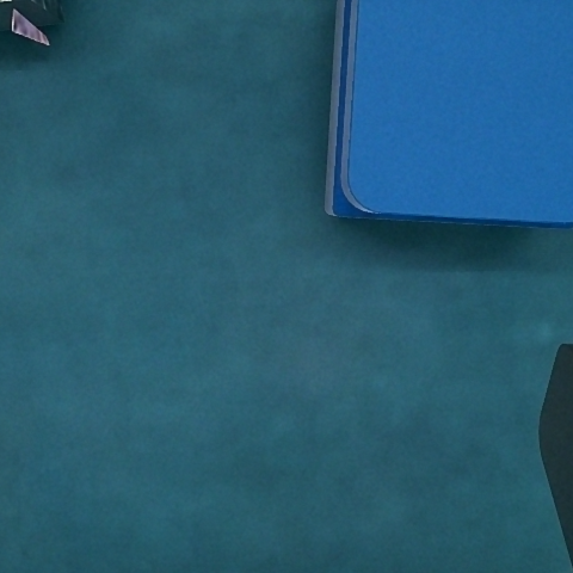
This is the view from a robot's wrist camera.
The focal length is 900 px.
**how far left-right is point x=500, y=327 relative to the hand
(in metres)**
0.072 metres to the right or so.

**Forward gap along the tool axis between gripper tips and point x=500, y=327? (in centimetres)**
Point x=500, y=327: 11.0 centimetres.

